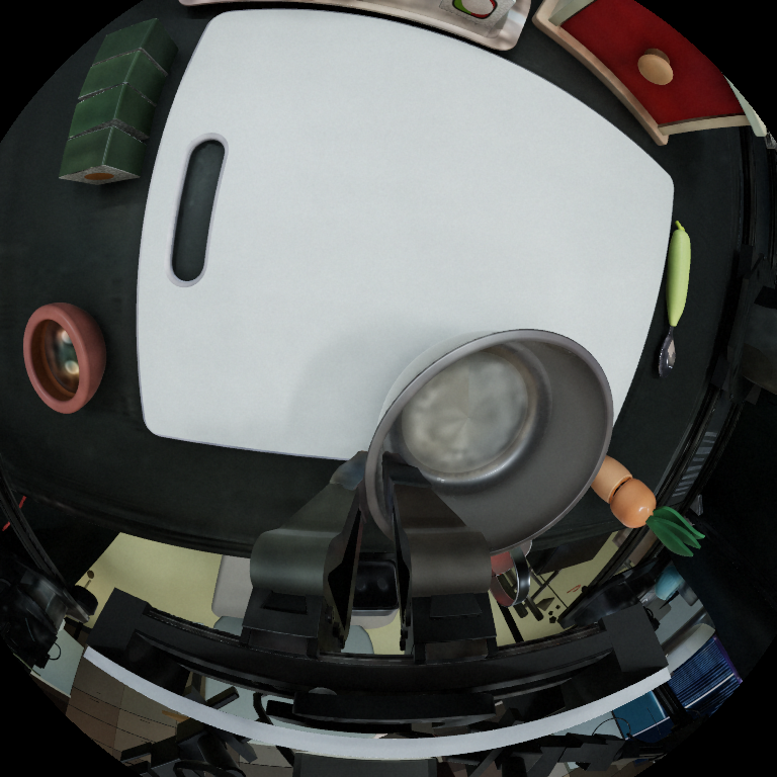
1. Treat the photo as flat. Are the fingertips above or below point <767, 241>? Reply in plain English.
In the photo, the fingertips are below point <767, 241>.
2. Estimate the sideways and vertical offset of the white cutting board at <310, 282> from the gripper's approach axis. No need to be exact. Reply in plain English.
The in-plane displacement from the gripper axis to the white cutting board at <310, 282> amounts to 4 cm left and 8 cm up.
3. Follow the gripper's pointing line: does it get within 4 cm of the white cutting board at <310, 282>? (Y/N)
N.
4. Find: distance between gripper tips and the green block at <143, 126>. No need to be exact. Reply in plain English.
Right now, the green block at <143, 126> is 22 cm from the gripper tips.
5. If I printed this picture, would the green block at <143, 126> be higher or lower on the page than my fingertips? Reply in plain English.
In the picture, the green block at <143, 126> appears higher than the fingertips.
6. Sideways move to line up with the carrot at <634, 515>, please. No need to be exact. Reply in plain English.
For the fingers to line up with the carrot at <634, 515>, the hand should shift 21 cm right.
